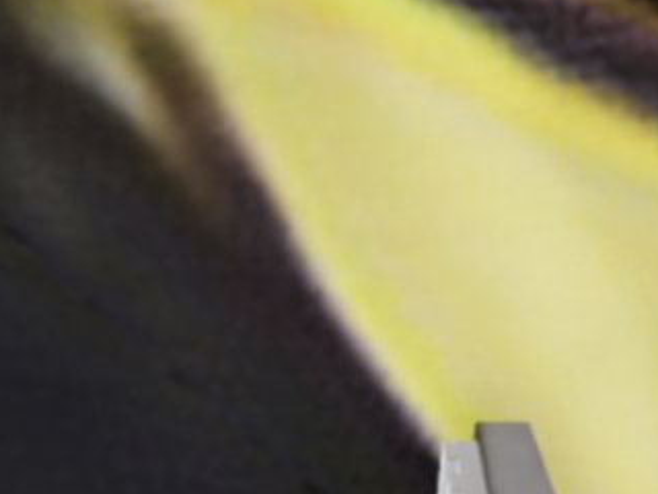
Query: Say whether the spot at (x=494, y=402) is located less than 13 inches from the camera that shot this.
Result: yep
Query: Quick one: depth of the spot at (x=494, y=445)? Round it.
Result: about 5 inches
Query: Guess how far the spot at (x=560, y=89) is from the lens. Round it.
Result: about 6 inches
